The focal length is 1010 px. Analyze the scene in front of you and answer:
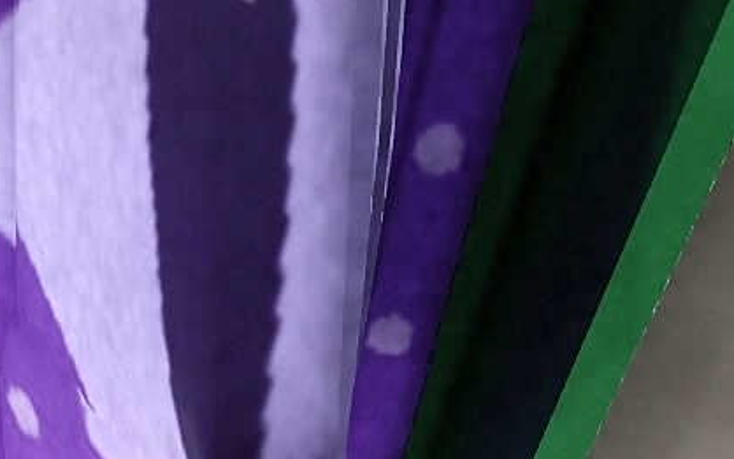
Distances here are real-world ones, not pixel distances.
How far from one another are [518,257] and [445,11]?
1.84 inches

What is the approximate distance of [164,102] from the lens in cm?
10.3

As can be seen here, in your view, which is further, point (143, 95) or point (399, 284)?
point (399, 284)

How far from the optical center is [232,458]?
9.2 centimetres

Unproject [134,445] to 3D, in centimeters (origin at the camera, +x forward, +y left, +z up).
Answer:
(12.3, 2.9, -2.7)

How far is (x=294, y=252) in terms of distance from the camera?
93 millimetres

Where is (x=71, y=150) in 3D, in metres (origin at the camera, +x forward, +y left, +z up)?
(0.119, 0.036, 0.010)

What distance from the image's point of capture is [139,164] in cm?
10.8

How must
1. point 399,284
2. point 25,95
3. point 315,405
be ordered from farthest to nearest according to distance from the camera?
point 399,284 → point 25,95 → point 315,405

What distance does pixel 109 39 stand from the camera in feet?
0.35

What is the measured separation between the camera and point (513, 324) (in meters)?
0.17

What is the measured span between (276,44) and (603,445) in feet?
0.49

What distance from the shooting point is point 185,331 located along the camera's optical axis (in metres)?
0.10

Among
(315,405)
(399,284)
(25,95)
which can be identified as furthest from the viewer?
(399,284)

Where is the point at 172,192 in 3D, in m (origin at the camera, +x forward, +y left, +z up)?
(0.103, 0.020, 0.004)

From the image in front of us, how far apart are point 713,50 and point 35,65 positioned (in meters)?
0.08

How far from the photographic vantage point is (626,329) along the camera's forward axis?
0.478 ft

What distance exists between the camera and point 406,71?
0.16 meters

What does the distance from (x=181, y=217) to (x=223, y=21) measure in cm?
2.1

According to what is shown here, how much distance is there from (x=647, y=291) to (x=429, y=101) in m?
0.04
